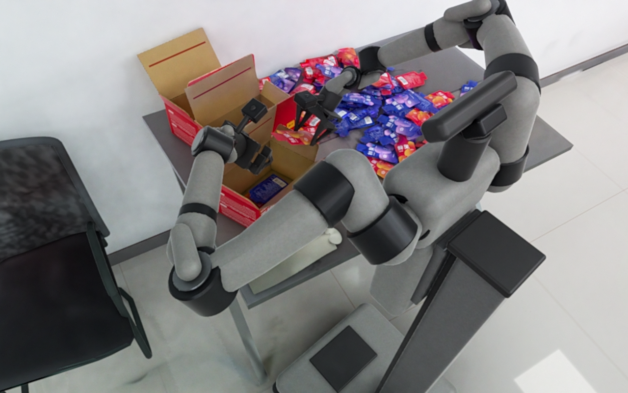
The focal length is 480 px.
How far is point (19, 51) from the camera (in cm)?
126.5
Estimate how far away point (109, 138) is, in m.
1.611
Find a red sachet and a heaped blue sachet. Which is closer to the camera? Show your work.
Red sachet: at (300, 137), depth ≈ 123.0 cm
Heaped blue sachet: at (374, 152), depth ≈ 154.5 cm
Depths: 123.0 < 154.5
Closer: red sachet
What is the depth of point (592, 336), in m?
2.022
